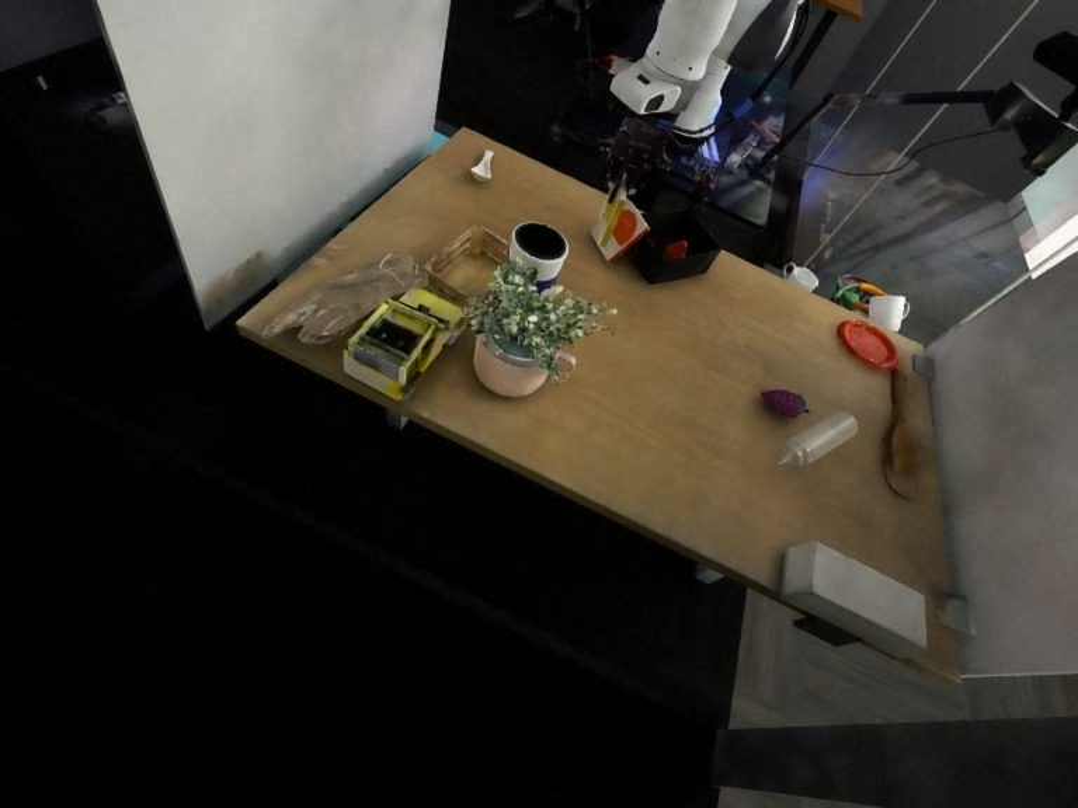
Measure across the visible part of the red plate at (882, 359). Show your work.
Real size: about 13.9 cm
Opposite edges: (844, 321), (892, 369)
Size in pixels = sqrt((892 - 844)^2 + (369 - 321)^2) = 68 px
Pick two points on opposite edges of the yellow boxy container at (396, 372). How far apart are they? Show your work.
Real size: about 11.4 cm
Opposite edges: (372, 314), (430, 363)
Size in pixels = sqrt((430 - 372)^2 + (363 - 314)^2) = 76 px
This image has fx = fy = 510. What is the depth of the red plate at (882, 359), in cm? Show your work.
Depth = focal length * real size / size in pixels = 510 * 13.9 / 68 = 104.2 cm
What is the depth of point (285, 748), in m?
1.069
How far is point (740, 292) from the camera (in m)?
1.096
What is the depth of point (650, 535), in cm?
74.6
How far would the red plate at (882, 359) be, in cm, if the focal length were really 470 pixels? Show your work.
Depth = focal length * real size / size in pixels = 470 * 13.9 / 68 = 96.1 cm
